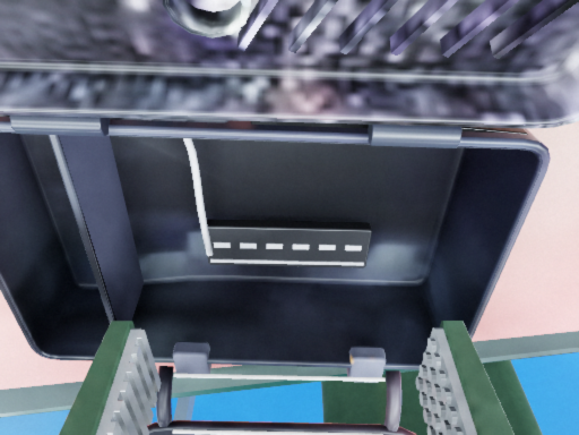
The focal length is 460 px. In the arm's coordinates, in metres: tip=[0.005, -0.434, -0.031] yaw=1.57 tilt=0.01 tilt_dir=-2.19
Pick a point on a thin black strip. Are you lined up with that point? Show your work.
Thin black strip: at (238, 235)
Spot straight below the gripper: (288, 246)
Gap right in the image ≈ -0.015 m
Gap up in the image ≈ 0.004 m
Image right, in the arm's axes = (cos(yaw), sin(yaw)) = (cos(1.57), sin(1.57)) = (0.001, 1.000)
Image up, in the arm's axes = (-sin(yaw), cos(yaw)) = (-1.000, 0.001)
Move = gap right × image right + gap up × image up = -0.015 × (0.001, 1.000) + 0.004 × (-1.000, 0.001) = (-0.004, -0.015) m
Goal = tip + move = (0.005, -0.434) + (-0.004, -0.015) = (0.001, -0.449) m
Length of the move = √((-0.004)² + (-0.015)²) = 0.016 m
Lined up (within 0.02 m)? 0.016 < 0.02, so yes
